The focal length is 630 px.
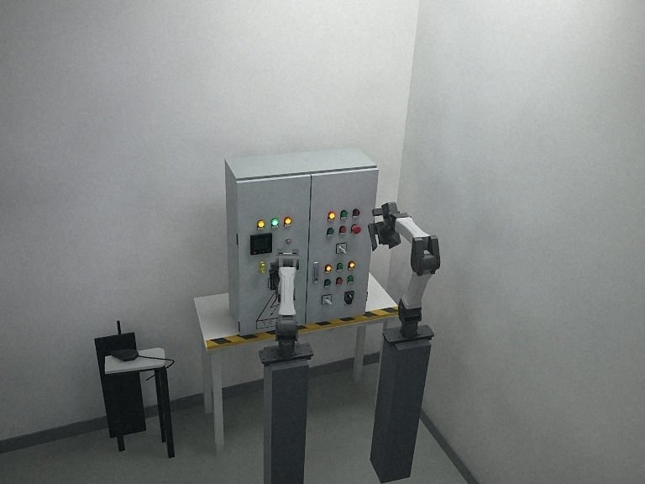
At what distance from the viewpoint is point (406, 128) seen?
329.7 cm

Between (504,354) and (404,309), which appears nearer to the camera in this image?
(404,309)

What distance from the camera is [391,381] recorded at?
2537 mm

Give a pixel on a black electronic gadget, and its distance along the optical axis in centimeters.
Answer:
(131,353), 301.2 centimeters

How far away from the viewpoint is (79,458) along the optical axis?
3.261 metres

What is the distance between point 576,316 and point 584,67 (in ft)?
2.938

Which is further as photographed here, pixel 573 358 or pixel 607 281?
pixel 573 358

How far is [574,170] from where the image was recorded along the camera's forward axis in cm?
225.3

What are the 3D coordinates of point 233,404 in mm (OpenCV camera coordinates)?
(-514, 942, 3654)

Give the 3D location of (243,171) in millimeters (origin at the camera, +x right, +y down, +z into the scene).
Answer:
(-339, -299, 2692)

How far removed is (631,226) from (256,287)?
158.0 centimetres

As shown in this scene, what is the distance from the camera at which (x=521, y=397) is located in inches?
107.66

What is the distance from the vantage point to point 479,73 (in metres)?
2.672

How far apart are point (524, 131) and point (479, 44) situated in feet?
1.495

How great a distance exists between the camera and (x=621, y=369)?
7.167ft

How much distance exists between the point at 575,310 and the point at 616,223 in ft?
1.299

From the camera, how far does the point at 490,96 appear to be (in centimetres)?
262.7

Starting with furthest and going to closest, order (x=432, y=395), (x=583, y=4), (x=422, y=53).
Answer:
(x=432, y=395)
(x=422, y=53)
(x=583, y=4)
